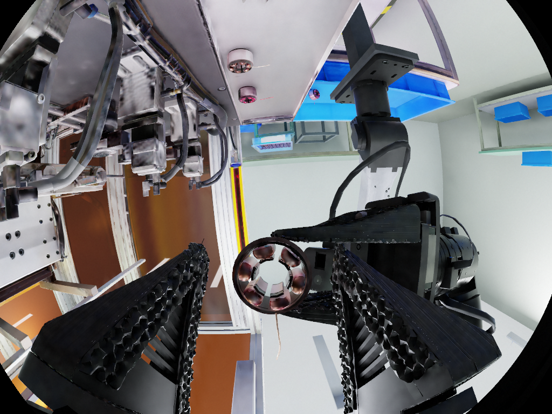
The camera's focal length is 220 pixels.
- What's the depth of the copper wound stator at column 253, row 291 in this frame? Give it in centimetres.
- 8.8 centimeters
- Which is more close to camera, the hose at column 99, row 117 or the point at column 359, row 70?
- The hose at column 99, row 117
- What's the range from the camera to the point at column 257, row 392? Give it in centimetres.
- 41.8 centimeters
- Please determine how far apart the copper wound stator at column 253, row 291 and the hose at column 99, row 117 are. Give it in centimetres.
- 11.7 centimeters
